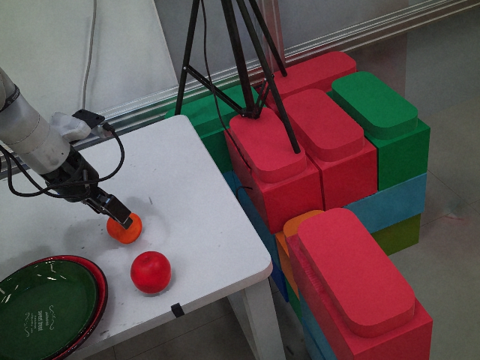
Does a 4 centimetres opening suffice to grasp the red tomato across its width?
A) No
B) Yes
A)

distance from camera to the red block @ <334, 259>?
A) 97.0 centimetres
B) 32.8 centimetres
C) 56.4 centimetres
A)

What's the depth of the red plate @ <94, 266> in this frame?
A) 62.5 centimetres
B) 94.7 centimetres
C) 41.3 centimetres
B)

